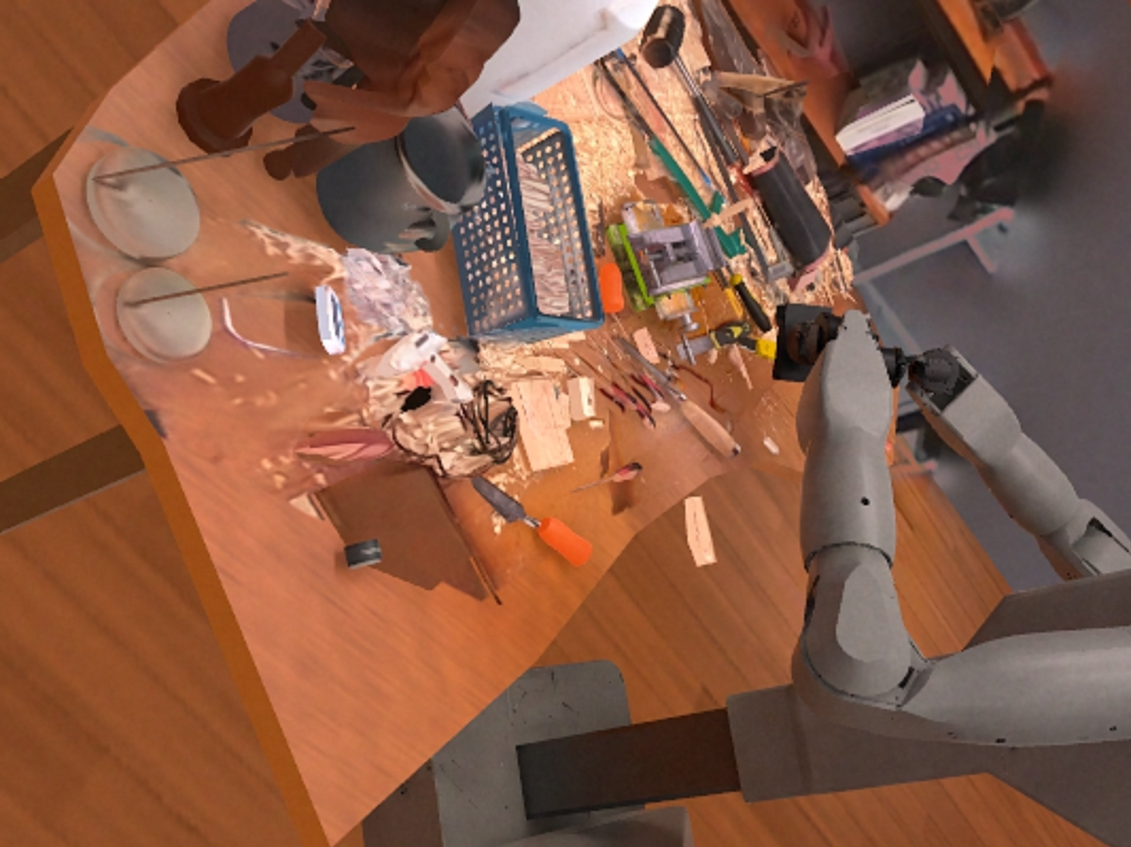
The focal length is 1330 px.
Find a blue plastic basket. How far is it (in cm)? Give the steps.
Pixel: (523, 126)
Edges: (497, 106), (539, 341)
Apparent size = √((539 − 497)² + (341 − 106)²) = 239 px
True size ≈ 29.2 cm
Depth = focal length × true size / apparent size = 1330 × 29.2 / 239 = 162.5 cm
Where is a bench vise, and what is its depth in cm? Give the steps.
Pixel: (646, 243)
Edges: (628, 294), (725, 259)
Apparent size = √((725 − 628)² + (294 − 259)²) = 103 px
True size ≈ 15.1 cm
Depth = focal length × true size / apparent size = 1330 × 15.1 / 103 = 195.0 cm
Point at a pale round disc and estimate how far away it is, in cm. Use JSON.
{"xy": [162, 296], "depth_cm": 125.6}
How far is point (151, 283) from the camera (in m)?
1.28
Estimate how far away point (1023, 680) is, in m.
1.31
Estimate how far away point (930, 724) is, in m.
1.31
